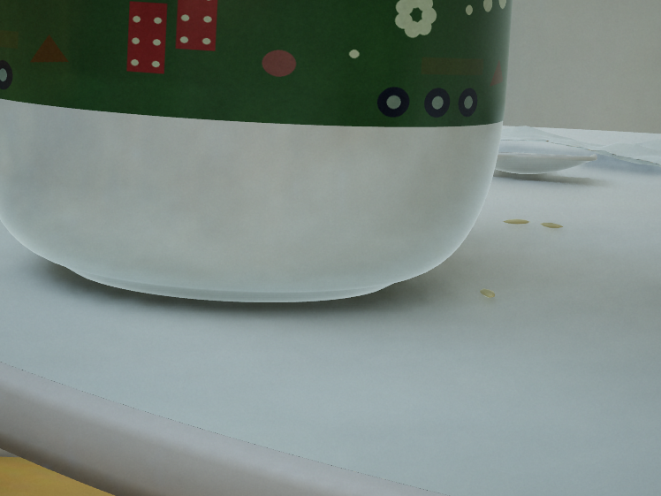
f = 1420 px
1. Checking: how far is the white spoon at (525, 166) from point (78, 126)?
About 12.7 inches.
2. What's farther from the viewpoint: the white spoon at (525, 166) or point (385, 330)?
The white spoon at (525, 166).
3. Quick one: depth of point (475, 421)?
About 8.6 inches.
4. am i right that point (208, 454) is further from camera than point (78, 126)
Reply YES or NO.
NO.
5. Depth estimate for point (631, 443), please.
About 8.3 inches.
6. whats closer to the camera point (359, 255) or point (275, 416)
Point (275, 416).
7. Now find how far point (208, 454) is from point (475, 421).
About 1.7 inches.
